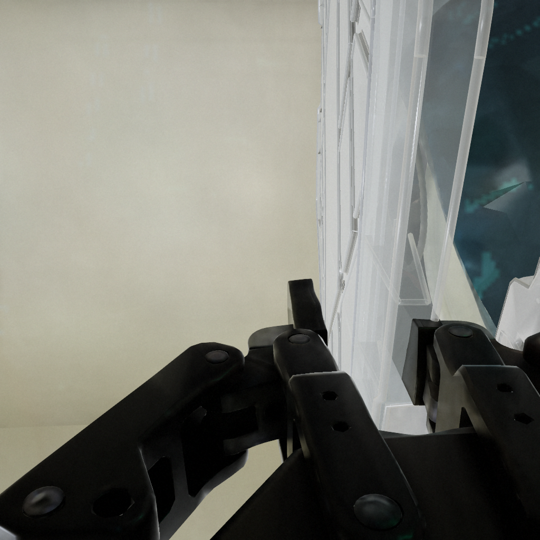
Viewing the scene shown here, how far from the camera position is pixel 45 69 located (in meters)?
1.238

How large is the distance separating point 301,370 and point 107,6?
121.9 centimetres

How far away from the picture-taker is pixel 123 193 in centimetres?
149.8

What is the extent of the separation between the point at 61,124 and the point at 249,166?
0.459m

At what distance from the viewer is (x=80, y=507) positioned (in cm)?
8.1

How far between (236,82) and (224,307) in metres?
0.798

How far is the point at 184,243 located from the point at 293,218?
322 mm

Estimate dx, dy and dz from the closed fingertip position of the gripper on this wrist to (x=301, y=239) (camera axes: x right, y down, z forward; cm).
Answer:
(6.7, -10.1, 148.8)

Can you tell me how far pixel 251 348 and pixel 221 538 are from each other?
0.060 meters

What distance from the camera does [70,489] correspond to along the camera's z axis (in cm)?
8.5

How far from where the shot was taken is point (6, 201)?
1491 mm

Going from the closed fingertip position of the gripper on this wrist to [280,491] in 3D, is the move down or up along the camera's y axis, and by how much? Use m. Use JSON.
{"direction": "down", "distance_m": 0.021}

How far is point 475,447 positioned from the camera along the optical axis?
0.096 metres

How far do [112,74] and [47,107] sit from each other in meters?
0.178

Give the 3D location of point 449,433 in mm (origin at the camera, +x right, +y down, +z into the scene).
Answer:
(32, 29, 101)

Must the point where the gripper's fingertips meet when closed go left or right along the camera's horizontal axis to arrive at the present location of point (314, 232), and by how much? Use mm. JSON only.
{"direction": "right", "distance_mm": 103}

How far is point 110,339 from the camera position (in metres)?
1.952

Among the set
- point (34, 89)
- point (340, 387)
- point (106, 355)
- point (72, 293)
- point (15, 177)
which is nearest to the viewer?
point (340, 387)

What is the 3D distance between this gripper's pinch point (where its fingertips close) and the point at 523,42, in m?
0.171

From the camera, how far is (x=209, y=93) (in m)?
1.304

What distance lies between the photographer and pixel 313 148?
4.706ft

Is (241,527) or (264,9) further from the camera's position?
(264,9)

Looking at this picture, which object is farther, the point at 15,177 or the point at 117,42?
the point at 15,177

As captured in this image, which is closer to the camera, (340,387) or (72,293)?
(340,387)

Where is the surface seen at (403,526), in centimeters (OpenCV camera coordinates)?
(1.6, 3.2, 7.1)

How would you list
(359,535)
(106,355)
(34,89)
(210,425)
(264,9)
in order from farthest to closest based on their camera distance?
(106,355) > (34,89) > (264,9) > (210,425) > (359,535)

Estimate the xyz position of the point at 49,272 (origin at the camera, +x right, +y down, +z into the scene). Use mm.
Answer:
(-654, 9, 1695)
